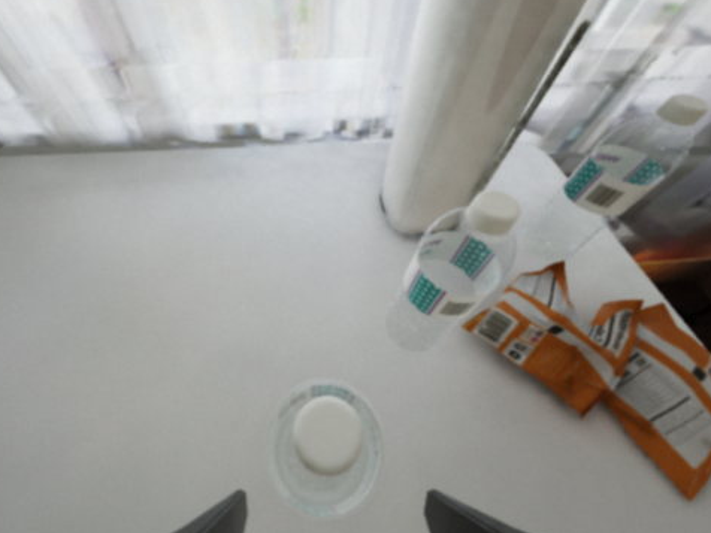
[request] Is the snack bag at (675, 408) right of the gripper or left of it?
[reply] The answer is right.
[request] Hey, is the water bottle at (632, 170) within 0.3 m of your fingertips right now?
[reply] no
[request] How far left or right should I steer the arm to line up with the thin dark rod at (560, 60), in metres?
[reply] My estimate is 0.189 m to the right.
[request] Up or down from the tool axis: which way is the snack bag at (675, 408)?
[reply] The gripper should go down.
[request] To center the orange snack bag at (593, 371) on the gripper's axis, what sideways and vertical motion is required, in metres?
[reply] It's 0.264 m to the right and 0.072 m down in the gripper's frame.
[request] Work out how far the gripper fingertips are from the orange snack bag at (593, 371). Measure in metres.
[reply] Around 0.324 m, I'd say.
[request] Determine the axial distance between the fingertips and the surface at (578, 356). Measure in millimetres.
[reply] Around 178 mm to go.
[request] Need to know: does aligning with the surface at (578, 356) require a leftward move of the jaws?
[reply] no
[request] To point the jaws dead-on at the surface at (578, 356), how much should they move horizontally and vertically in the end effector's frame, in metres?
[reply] To center the surface at (578, 356) on the tool axis, the gripper moves 0.250 m to the right and 0.058 m down.
